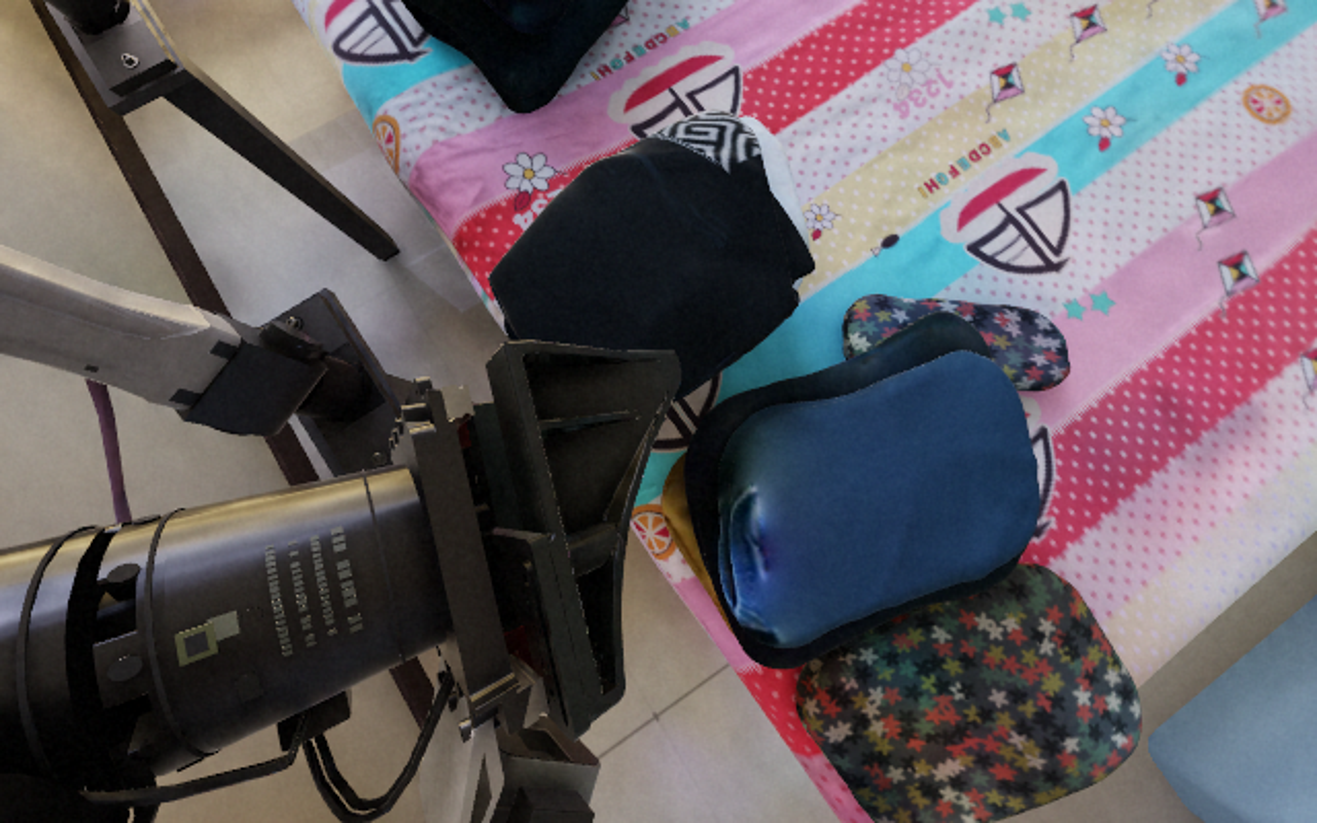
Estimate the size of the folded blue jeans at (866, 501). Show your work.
Real size: about 29.0 cm
Opposite edges: (718, 545), (1034, 452)
Size in pixels = sqrt((1034 - 718)^2 + (545 - 452)^2) = 329 px
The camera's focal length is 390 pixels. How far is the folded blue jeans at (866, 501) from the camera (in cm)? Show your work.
Distance = focal length * real size / size in pixels = 390 * 29.0 / 329 = 34.4 cm
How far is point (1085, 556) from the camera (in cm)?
44.1
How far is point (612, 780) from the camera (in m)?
0.860
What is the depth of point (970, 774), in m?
0.374
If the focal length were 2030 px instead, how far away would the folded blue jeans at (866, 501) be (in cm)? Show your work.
Distance = focal length * real size / size in pixels = 2030 * 29.0 / 329 = 178.9 cm
